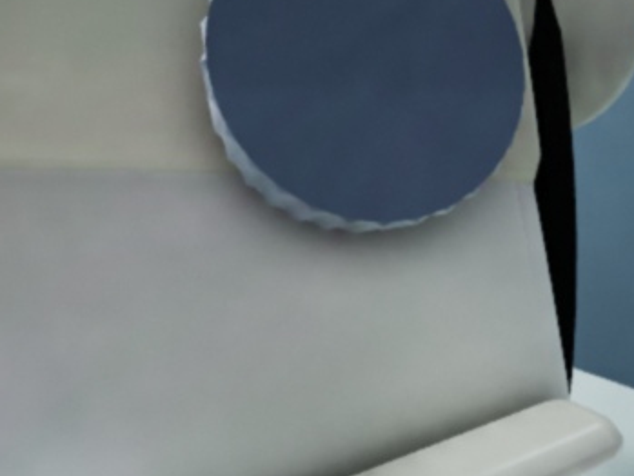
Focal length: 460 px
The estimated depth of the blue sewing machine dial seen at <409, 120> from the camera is 6.5cm.
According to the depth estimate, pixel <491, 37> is 6.8cm from the camera.
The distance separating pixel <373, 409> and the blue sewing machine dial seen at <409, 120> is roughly 5.0cm.
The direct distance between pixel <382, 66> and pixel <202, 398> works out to 5.9cm.
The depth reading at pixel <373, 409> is 8.2cm.
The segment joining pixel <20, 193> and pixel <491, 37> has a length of 7.8cm.
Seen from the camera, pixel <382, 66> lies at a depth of 6.5cm.
